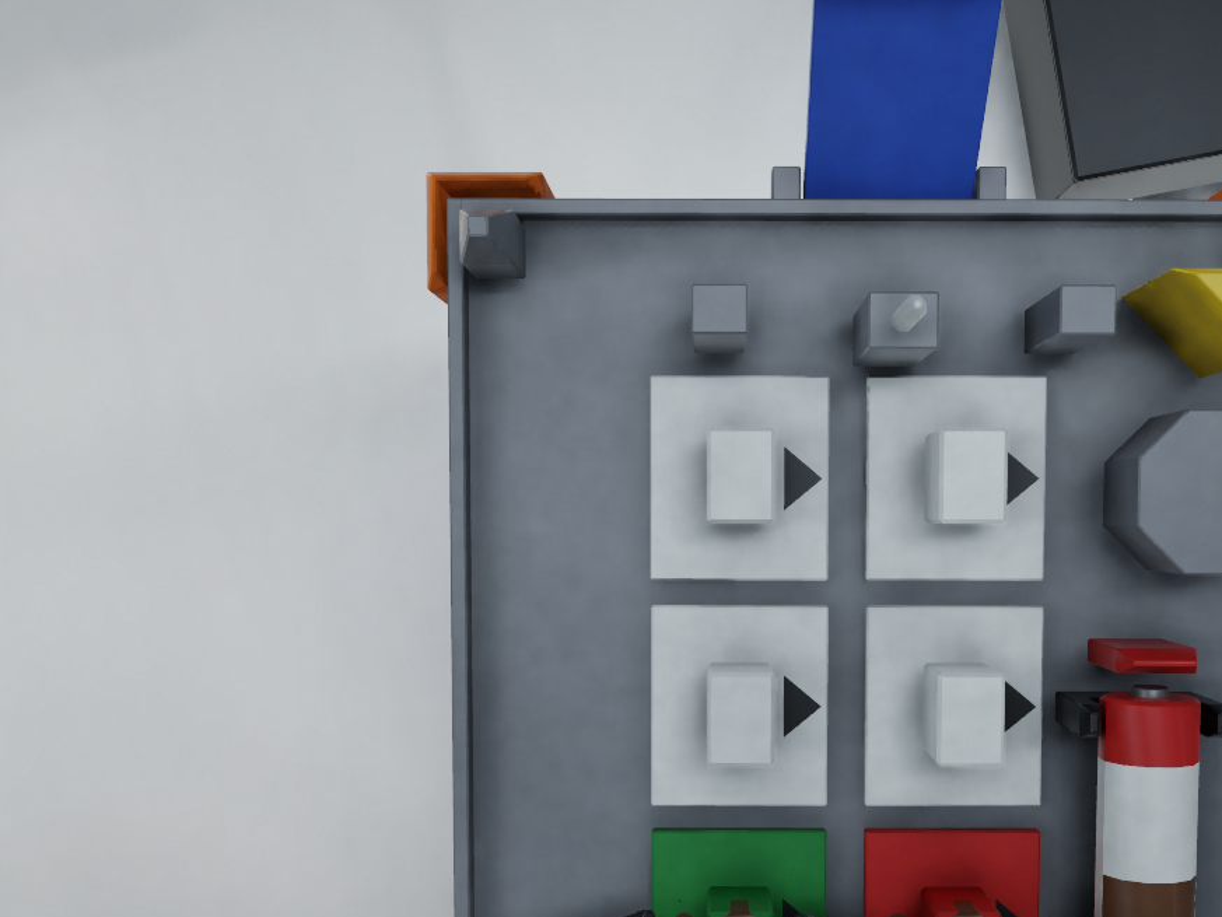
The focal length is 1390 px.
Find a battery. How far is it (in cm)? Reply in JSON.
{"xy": [1154, 718], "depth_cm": 20.0}
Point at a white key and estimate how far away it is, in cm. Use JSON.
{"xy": [711, 664], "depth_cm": 21.7}
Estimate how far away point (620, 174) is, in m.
0.35
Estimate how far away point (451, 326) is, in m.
0.21
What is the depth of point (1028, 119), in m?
0.34
